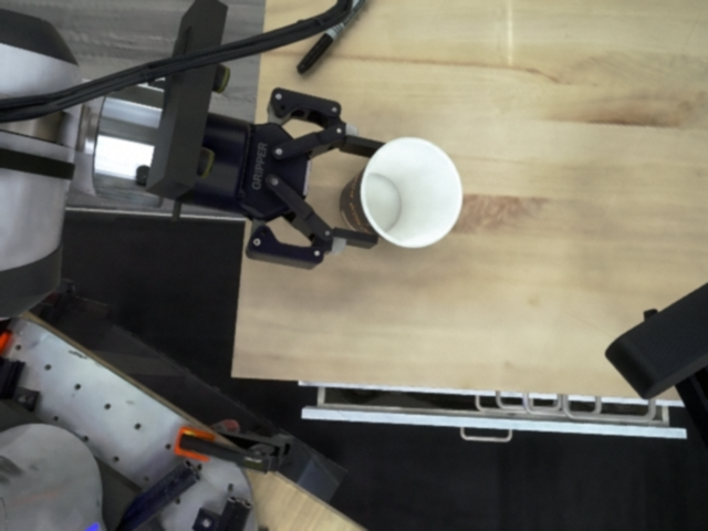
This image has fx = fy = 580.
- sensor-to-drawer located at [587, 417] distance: 26 in
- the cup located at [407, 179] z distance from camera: 21 in
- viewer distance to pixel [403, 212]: 22 in
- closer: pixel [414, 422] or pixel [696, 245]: pixel [696, 245]
